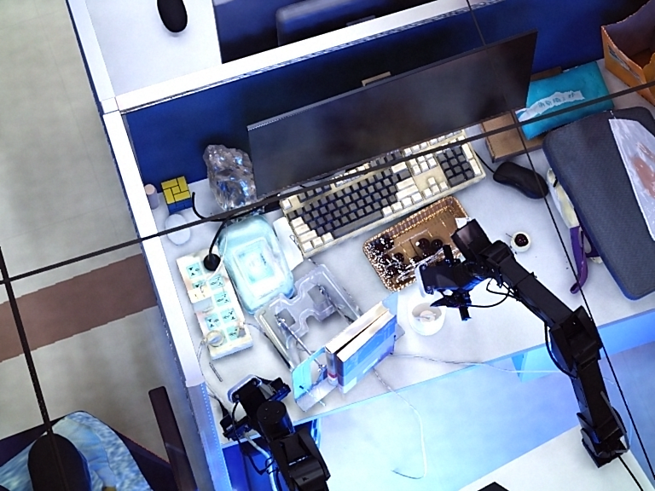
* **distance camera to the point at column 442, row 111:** 4.29m.
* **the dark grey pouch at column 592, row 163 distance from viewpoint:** 4.45m.
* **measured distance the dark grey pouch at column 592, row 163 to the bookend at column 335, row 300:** 0.63m.
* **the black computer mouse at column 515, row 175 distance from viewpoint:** 4.51m.
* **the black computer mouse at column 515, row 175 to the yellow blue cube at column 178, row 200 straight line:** 0.74m.
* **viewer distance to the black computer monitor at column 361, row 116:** 4.16m.
